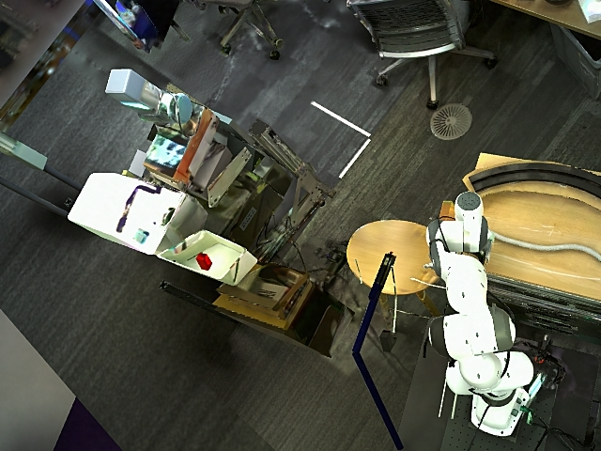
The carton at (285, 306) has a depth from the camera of 2.8 meters.
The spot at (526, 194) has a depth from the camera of 2.4 meters.
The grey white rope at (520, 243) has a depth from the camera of 2.3 meters.
